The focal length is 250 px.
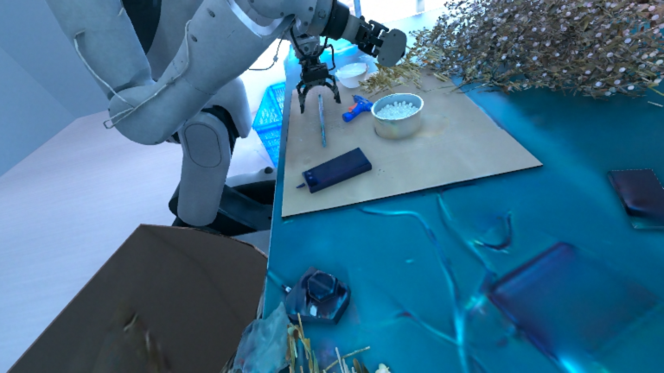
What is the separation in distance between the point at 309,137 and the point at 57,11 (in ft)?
1.627

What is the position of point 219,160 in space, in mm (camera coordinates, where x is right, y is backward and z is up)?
(-361, -794, 84)

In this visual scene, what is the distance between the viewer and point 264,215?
1.192 metres

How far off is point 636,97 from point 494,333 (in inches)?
24.74

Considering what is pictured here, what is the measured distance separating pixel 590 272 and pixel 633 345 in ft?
0.284

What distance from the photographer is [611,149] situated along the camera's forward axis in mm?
469

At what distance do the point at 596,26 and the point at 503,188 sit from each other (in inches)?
19.16

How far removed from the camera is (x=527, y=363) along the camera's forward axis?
0.288 meters

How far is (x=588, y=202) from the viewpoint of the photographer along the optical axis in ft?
1.336

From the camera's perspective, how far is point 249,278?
0.764 m

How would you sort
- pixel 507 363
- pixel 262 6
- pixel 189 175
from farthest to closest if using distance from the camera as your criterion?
pixel 189 175 → pixel 262 6 → pixel 507 363

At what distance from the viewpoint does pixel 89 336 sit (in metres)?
0.554

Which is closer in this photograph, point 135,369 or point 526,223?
point 526,223

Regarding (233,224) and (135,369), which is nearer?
(135,369)

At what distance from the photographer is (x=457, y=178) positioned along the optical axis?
19.35 inches

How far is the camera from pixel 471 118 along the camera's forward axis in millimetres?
613

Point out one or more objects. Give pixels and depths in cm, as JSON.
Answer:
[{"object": "dark faceted block", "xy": [312, 293], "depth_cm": 35.3}, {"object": "dark blue power bank", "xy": [313, 176], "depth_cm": 55.8}, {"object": "white bowl", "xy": [349, 73], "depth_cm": 91.3}, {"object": "dark phone", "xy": [637, 184], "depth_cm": 40.1}]

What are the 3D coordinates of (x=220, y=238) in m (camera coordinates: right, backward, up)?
(-0.256, -0.571, -0.121)
